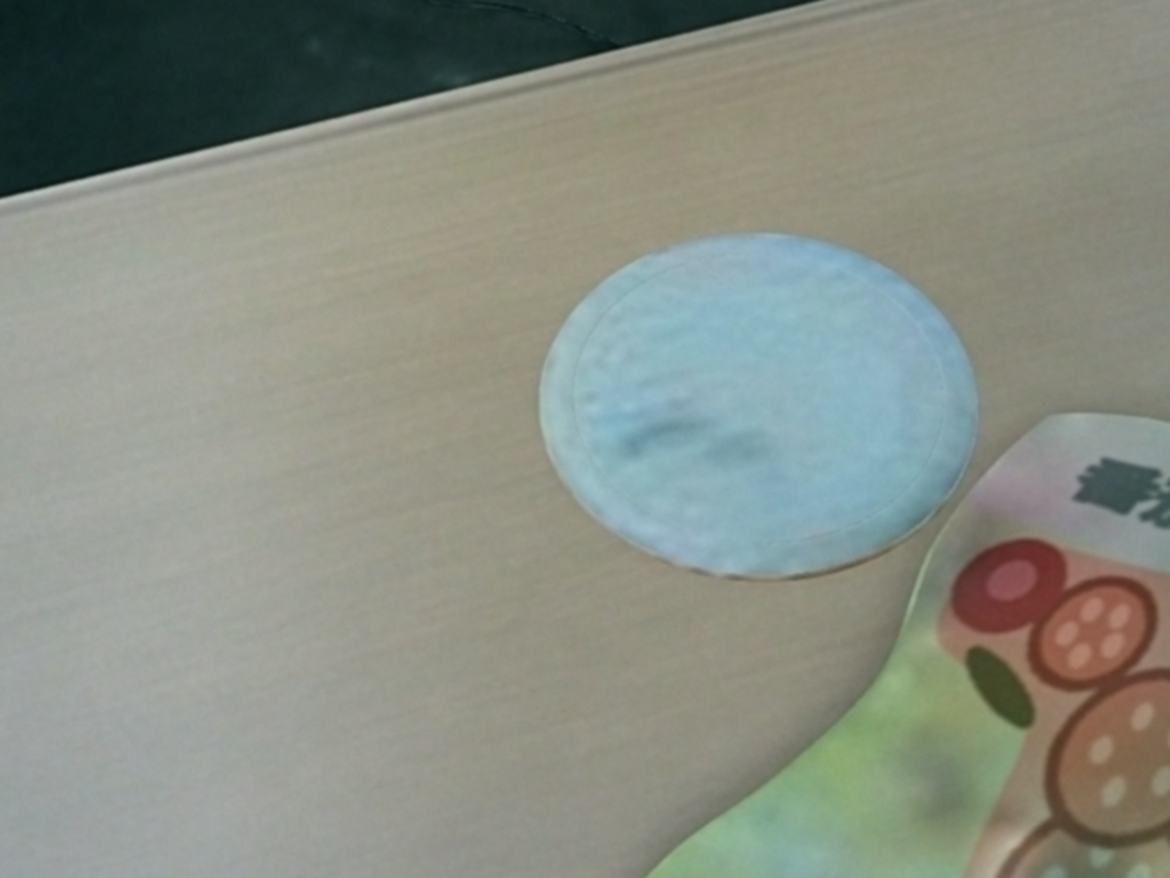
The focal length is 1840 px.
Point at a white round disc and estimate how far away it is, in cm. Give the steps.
Location: (802, 369)
Endpoints: (539, 407), (979, 407)
Size in the image = 979 - 539 = 440 px
Actual size ≈ 7.7 cm
Depth = focal length * actual size / size in the image = 1840 * 7.7 / 440 = 32.2 cm
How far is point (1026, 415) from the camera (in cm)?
32.1
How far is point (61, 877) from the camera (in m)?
0.279
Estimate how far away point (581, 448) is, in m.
0.321
